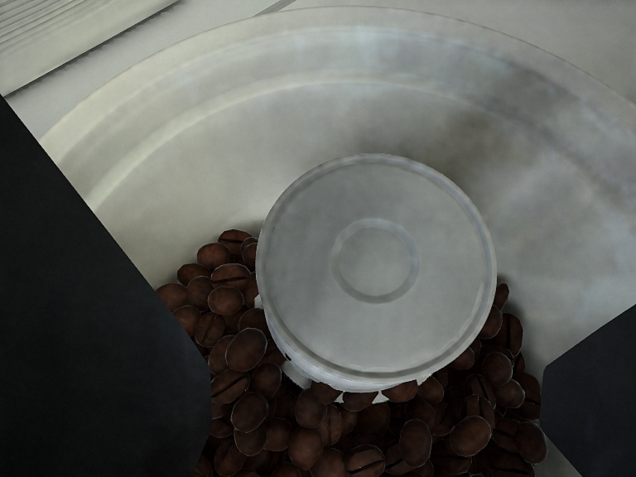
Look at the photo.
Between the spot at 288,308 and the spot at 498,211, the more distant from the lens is the spot at 498,211.
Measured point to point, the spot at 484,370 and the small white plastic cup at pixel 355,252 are 2.4 in apart.
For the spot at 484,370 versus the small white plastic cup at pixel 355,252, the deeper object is the spot at 484,370.
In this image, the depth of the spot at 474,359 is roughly 4.4 in.
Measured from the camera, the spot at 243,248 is 4.7 in away.
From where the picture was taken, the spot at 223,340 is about 4.0 in away.
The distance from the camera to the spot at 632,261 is 3.7 in.
